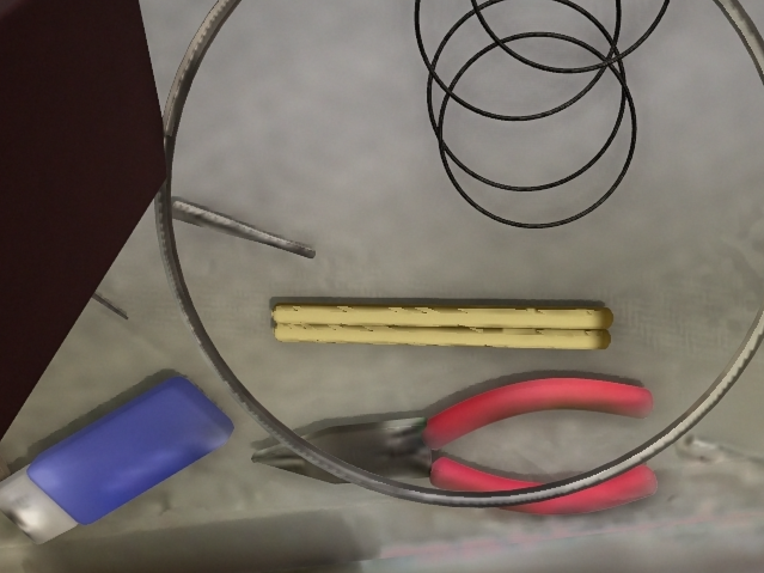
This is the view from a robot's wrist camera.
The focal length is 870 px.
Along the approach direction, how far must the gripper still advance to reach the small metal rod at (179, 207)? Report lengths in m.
0.155 m
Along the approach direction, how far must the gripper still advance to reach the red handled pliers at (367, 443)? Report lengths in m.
0.132 m
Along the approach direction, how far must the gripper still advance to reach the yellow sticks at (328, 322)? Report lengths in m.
0.144 m
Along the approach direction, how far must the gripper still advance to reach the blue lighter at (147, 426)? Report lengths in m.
0.130 m
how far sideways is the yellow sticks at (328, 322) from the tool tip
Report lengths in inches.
left by 1.9 in
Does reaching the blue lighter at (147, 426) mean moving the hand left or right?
left
